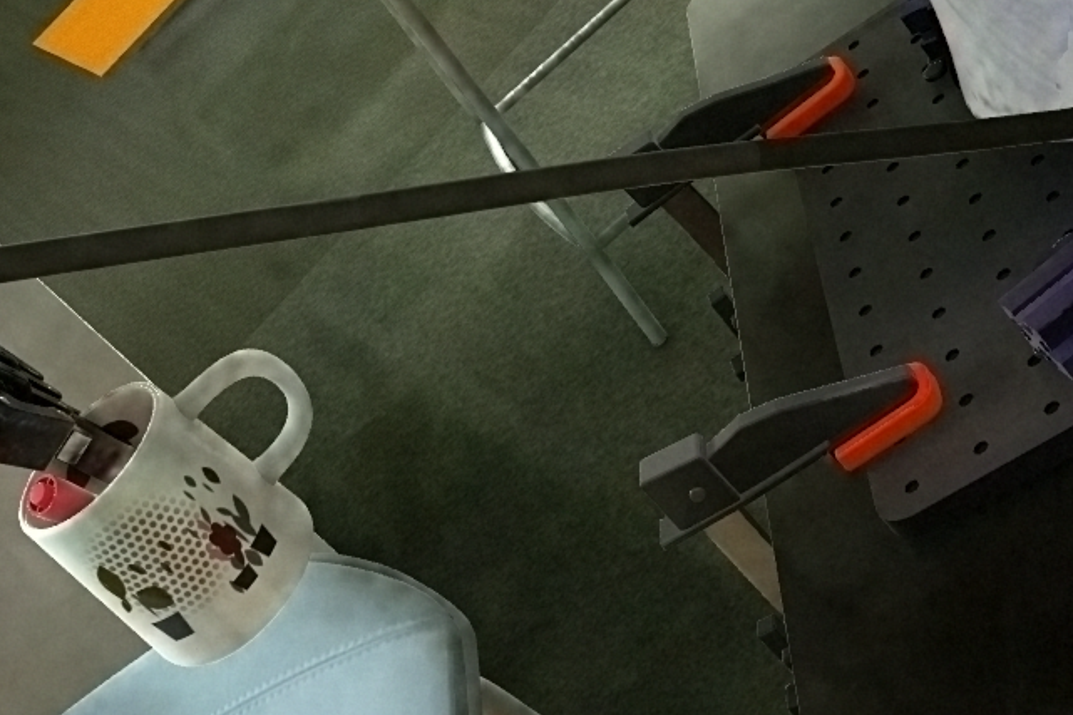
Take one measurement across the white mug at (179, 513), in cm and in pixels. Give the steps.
Actual span: about 13.4 cm
Edges: (101, 601), (299, 380)
Apparent span = sqrt((299 - 101)^2 + (601 - 380)^2) = 297 px
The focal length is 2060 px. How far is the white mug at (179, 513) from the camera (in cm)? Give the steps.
Distance = focal length * actual span / apparent span = 2060 * 13.4 / 297 = 92.9 cm
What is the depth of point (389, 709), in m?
1.075
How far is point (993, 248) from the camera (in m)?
0.723
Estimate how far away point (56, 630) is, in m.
2.088
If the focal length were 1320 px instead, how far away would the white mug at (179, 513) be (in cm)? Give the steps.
Distance = focal length * actual span / apparent span = 1320 * 13.4 / 297 = 59.6 cm
